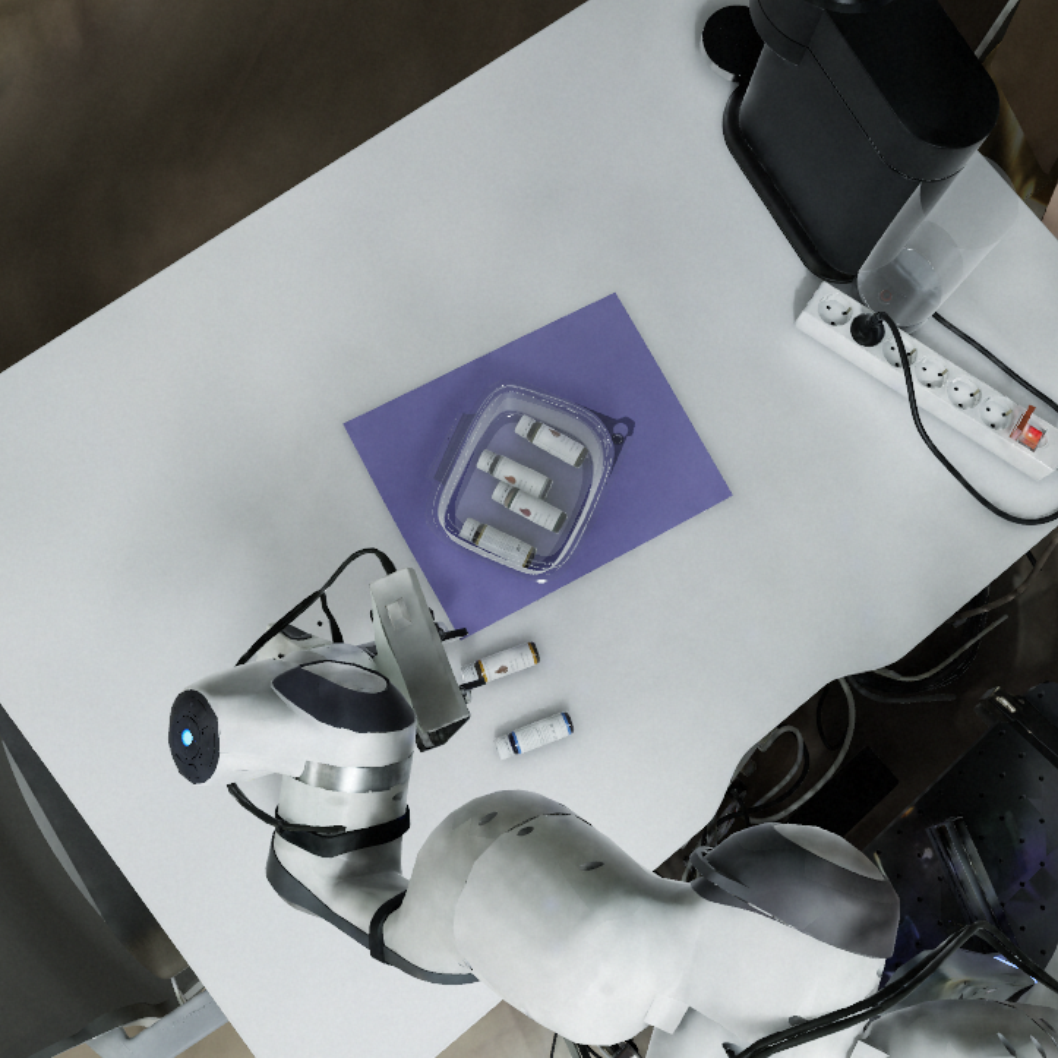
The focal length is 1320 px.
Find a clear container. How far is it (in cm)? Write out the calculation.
Location: (533, 505)
Edge pixels: (482, 561), (557, 395)
Size in pixels = √((557 - 482)² + (561 - 395)²) = 182 px
True size ≈ 18.8 cm
Distance from the camera = focal length · true size / size in pixels = 1320 · 18.8 / 182 = 136.4 cm
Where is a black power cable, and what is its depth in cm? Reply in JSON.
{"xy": [1006, 517], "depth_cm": 142.6}
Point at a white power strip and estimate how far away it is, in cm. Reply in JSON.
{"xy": [1006, 439], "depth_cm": 141.6}
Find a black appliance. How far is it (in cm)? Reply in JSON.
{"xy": [853, 157], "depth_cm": 130.7}
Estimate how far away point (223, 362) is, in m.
1.382
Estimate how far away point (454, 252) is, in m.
1.442
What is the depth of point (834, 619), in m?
1.390
